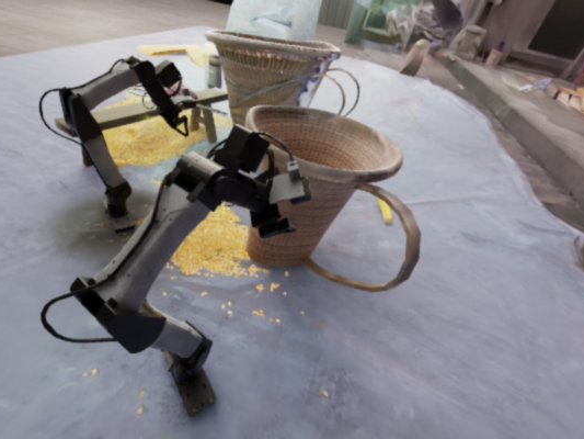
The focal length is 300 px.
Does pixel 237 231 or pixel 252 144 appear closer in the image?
pixel 252 144

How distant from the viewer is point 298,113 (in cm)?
112.1

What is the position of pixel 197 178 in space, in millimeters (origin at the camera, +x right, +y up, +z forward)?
(-135, 59, 427)

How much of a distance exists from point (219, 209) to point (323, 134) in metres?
0.545

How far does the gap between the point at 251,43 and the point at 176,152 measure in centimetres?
69.5

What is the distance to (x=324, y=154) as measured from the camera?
1133 millimetres

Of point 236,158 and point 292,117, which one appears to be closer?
point 236,158

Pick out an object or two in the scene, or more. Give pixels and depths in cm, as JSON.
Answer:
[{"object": "wicker basket", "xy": [262, 67], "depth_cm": 136.7}]

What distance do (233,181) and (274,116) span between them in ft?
2.241

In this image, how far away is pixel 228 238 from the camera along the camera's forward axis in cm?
112.2

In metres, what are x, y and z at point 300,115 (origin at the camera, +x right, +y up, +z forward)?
(0.033, 0.387, 1.127)

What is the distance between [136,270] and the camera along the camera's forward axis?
15.77 inches

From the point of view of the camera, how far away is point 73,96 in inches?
32.19

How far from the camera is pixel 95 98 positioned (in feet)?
2.833

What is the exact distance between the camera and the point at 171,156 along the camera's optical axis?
158.9cm

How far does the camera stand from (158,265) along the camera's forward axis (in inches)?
16.86

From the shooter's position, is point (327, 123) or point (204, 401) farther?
point (327, 123)

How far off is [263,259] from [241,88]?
2.978ft
